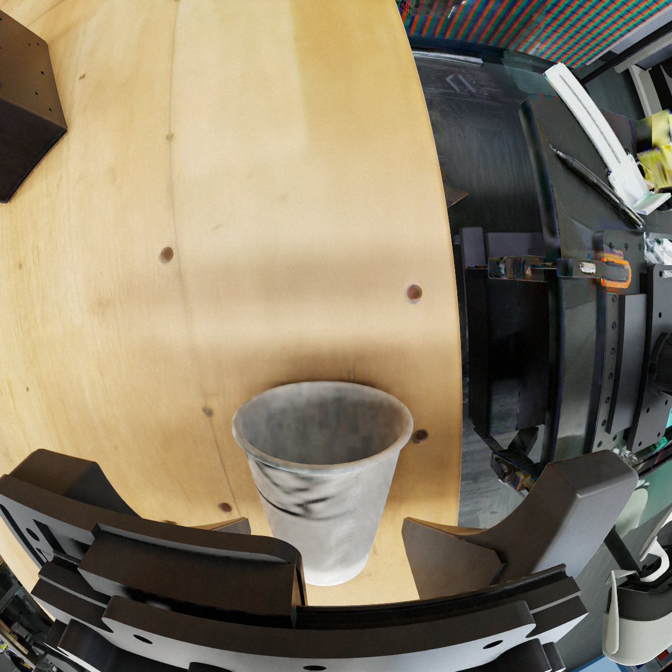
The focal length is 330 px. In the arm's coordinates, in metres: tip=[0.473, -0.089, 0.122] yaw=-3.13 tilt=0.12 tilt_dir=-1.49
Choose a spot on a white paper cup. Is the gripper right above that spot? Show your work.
White paper cup: pixel (331, 438)
Spot straight below the gripper: (326, 481)
Error right in the picture ≈ 0.002 m
Error up in the picture ≈ 0.030 m
Picture right, in the arm's axes = (cos(yaw), sin(yaw)) = (cos(-3.13), sin(-3.13)) = (-1.000, -0.012)
Picture up, in the arm's axes = (-sin(yaw), cos(yaw)) = (0.012, -1.000)
Move = error right × picture right + error up × picture up = 0.002 × (-1.000, -0.012) + 0.030 × (0.012, -1.000) = (-0.002, -0.030) m
New position = tip + move = (0.473, -0.089) + (-0.002, -0.030) = (0.471, -0.119) m
Distance to move = √((-0.002)² + (-0.030)²) = 0.030 m
Lined up (within 0.02 m)? 0.030 ≥ 0.02, so no
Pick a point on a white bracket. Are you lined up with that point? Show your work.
White bracket: pixel (611, 148)
Spot straight below the gripper: (326, 481)
Error right in the picture ≈ 0.284 m
Error up in the picture ≈ 0.266 m
Picture right, in the arm's axes = (cos(yaw), sin(yaw)) = (cos(-3.13), sin(-3.13)) = (-1.000, -0.012)
Picture up, in the arm's axes = (-sin(yaw), cos(yaw)) = (0.012, -1.000)
Move = error right × picture right + error up × picture up = 0.284 × (-1.000, -0.012) + 0.266 × (0.012, -1.000) = (-0.281, -0.269) m
New position = tip + move = (0.473, -0.089) + (-0.281, -0.269) = (0.192, -0.358) m
Distance to move = √((-0.281)² + (-0.269)²) = 0.389 m
Lined up (within 0.02 m)? 0.389 ≥ 0.02, so no
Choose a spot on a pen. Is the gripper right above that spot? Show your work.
Pen: pixel (576, 165)
Spot straight below the gripper: (326, 481)
Error right in the picture ≈ 0.217 m
Error up in the picture ≈ 0.229 m
Picture right, in the arm's axes = (cos(yaw), sin(yaw)) = (cos(-3.13), sin(-3.13)) = (-1.000, -0.012)
Picture up, in the arm's axes = (-sin(yaw), cos(yaw)) = (0.012, -1.000)
Move = error right × picture right + error up × picture up = 0.217 × (-1.000, -0.012) + 0.229 × (0.012, -1.000) = (-0.214, -0.232) m
New position = tip + move = (0.473, -0.089) + (-0.214, -0.232) = (0.259, -0.321) m
Distance to move = √((-0.214)² + (-0.232)²) = 0.316 m
Lined up (within 0.02 m)? 0.316 ≥ 0.02, so no
